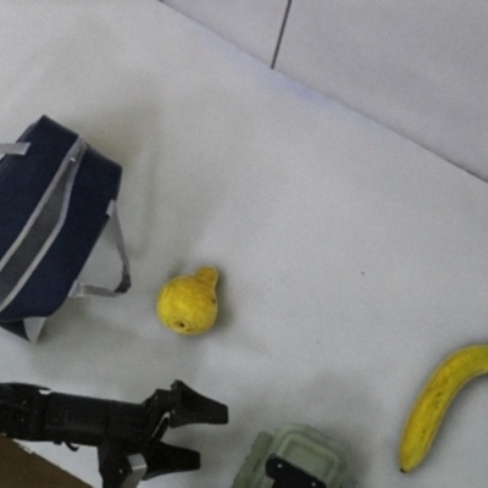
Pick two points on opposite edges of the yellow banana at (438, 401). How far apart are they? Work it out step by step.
True span ≈ 16.7 cm
Edge pixels: (399, 454), (480, 345)
Span in the image = √((480 − 399)² + (454 − 345)²) = 136 px
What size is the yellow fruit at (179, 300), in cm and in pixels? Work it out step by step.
True span ≈ 7.2 cm
Edge pixels: (157, 300), (216, 300)
Span in the image = 216 − 157 = 59 px
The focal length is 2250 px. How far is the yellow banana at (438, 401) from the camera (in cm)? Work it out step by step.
Distance = focal length × true span / span in the image = 2250 × 16.7 / 136 = 276.3 cm
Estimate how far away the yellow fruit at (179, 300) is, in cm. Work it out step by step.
Distance = focal length × true span / span in the image = 2250 × 7.2 / 59 = 274.6 cm
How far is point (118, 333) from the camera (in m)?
2.788
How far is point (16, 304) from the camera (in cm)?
262.0
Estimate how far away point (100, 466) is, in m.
2.617
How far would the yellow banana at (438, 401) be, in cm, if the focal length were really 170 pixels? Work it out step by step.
Distance = focal length × true span / span in the image = 170 × 16.7 / 136 = 20.9 cm
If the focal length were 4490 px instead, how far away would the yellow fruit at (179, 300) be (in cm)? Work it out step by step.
Distance = focal length × true span / span in the image = 4490 × 7.2 / 59 = 547.9 cm
